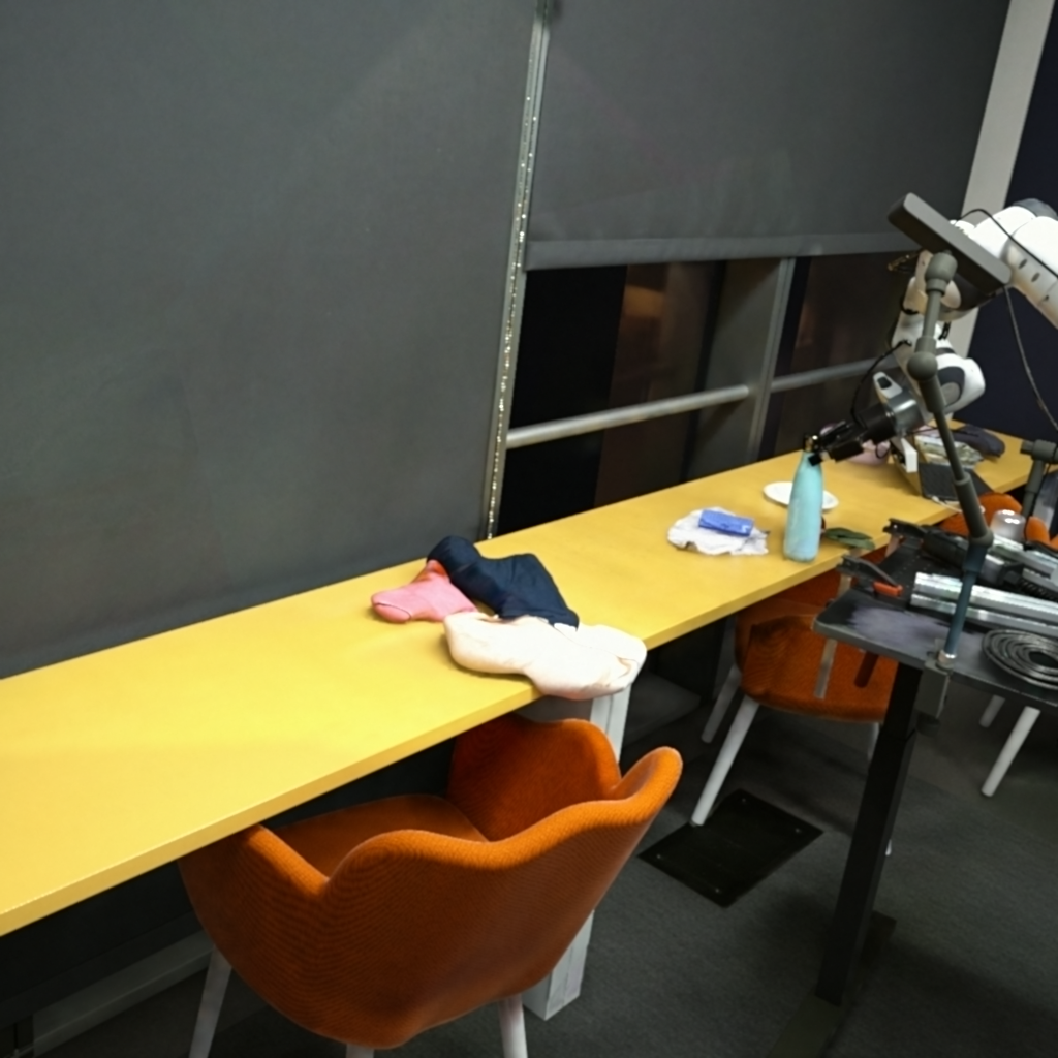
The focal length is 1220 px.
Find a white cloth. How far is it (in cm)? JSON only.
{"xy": [680, 536], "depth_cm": 252.6}
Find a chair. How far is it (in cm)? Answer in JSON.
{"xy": [325, 916], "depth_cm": 147.5}
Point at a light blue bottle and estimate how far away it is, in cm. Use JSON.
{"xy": [802, 516], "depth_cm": 243.9}
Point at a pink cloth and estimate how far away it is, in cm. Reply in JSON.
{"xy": [438, 594], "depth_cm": 205.1}
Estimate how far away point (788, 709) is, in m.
2.73
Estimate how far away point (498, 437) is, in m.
2.37
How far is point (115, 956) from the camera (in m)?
2.08
